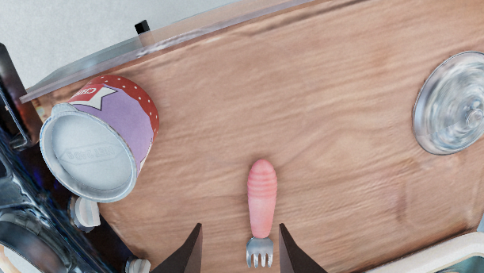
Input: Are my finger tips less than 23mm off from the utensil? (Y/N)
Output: N.
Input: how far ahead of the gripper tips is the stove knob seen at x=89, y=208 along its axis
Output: ~41mm.
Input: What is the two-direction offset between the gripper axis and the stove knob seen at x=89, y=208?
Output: 130mm left, 13mm down.
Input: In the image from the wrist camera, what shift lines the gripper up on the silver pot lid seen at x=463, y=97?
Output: 163mm right, 85mm up.
